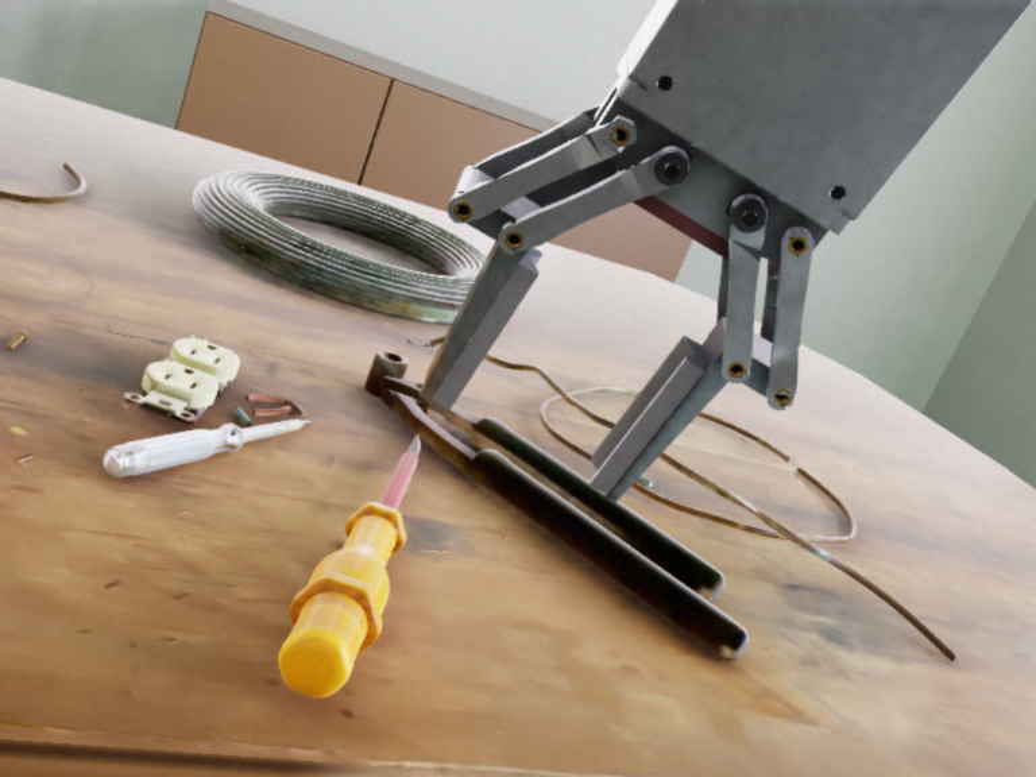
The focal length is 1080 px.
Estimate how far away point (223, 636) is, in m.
0.375
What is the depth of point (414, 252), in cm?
94.8
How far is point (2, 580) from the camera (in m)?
0.359
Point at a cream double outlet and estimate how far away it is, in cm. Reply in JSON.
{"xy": [173, 377], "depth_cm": 51.2}
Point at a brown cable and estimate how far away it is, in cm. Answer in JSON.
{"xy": [819, 552], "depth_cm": 57.6}
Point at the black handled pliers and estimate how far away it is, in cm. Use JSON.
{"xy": [683, 590], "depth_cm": 50.1}
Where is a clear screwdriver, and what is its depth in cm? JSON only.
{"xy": [190, 444], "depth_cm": 47.1}
